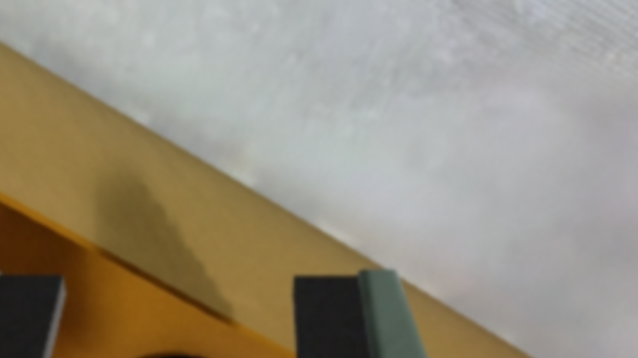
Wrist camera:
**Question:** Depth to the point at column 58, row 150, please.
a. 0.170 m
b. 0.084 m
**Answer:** a.

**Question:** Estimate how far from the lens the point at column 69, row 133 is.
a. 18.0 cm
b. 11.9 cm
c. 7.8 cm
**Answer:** a.

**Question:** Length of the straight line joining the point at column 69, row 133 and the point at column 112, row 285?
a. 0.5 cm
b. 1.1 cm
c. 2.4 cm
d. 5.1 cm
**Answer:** d.

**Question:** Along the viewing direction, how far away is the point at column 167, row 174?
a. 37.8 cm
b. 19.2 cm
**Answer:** b.

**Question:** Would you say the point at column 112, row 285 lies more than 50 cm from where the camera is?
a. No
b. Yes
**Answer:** a.

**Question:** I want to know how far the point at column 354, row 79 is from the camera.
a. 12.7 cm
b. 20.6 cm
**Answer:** b.

